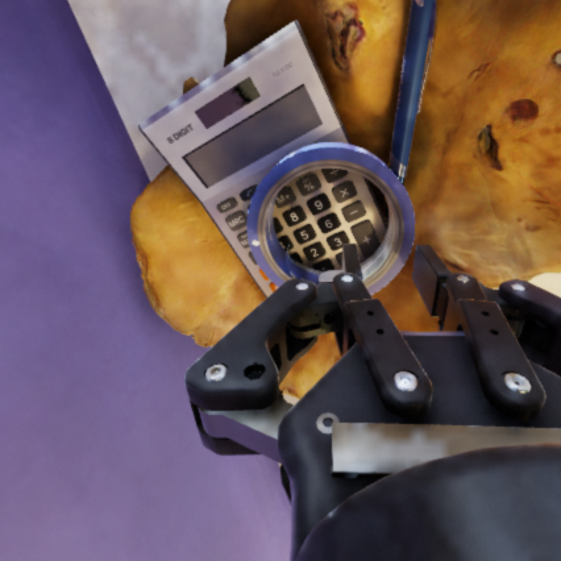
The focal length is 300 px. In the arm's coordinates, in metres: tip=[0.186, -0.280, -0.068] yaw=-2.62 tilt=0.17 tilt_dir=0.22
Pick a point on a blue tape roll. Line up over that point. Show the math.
Blue tape roll: at (361, 163)
Where the gripper would land: (384, 241)
Error right in the image: about -0.015 m
Error up in the image: about 0.050 m
Image right, in the arm's axes = (cos(yaw), sin(yaw)) = (cos(-2.62), sin(-2.62)) = (-0.867, -0.498)
Image up, in the arm's axes = (-sin(yaw), cos(yaw)) = (0.498, -0.867)
Move = error right * image right + error up * image up = -0.015 * (-0.867, -0.498) + 0.050 * (0.498, -0.867) = (0.038, -0.036) m
New position = tip + move = (0.186, -0.280) + (0.038, -0.036) = (0.224, -0.316) m
Length of the move = sqrt(0.038^2 + (-0.036)^2) = 0.052 m
Lined up already (within 0.02 m)? 0.052 >= 0.02, so no
